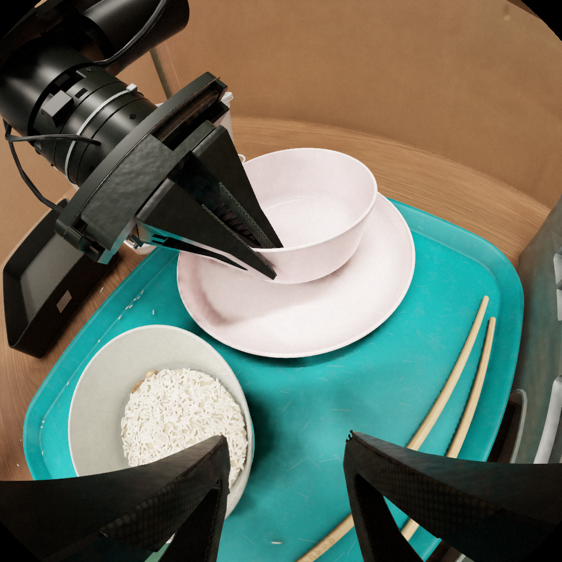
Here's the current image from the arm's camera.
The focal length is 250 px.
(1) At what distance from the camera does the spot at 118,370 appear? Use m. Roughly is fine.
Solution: 0.14 m
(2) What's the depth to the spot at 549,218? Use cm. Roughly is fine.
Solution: 12 cm
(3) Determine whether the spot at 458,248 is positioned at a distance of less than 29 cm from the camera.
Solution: Yes
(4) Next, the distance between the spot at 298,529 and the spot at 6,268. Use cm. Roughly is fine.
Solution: 55 cm
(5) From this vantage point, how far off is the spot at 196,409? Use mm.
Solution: 134 mm
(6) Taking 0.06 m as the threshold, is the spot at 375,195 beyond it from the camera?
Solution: Yes
